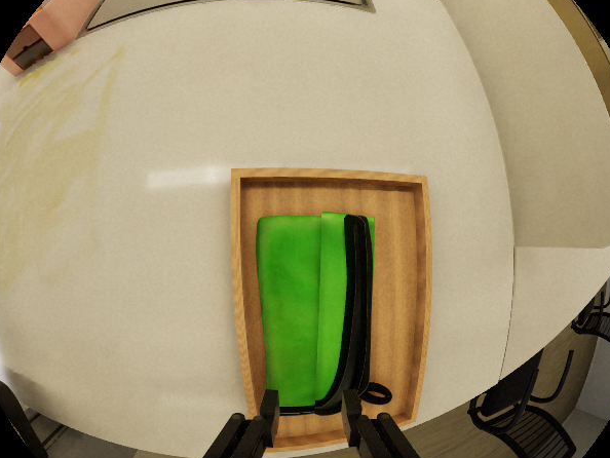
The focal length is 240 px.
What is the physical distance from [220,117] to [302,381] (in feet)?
0.89

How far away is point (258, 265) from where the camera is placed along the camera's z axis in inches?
7.96

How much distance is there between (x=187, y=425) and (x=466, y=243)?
0.40 metres

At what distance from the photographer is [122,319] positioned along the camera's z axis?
189 millimetres

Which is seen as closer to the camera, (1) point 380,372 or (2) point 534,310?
(1) point 380,372

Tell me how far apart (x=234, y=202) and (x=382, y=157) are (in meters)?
0.16

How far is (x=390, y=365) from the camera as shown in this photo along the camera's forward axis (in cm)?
22.5

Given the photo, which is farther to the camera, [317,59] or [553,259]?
[553,259]

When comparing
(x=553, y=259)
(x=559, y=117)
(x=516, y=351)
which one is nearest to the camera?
(x=559, y=117)

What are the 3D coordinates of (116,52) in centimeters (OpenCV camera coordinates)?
(-25.7, -24.1, 19.8)

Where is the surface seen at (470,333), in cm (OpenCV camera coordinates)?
(22.5, 14.1, 25.5)

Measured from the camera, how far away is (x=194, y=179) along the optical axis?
0.695 feet

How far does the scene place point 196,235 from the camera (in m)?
0.21

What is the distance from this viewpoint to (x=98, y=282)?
18.7 cm

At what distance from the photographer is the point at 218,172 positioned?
216mm

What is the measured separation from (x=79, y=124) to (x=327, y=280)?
343mm

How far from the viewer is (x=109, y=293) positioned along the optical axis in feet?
0.62

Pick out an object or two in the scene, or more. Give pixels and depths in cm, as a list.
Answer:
- flat rectangular panel [366,1]: 26.4 cm
- wooden tray wall [422,308]: 22.1 cm
- green cloth [321,263]: 20.6 cm
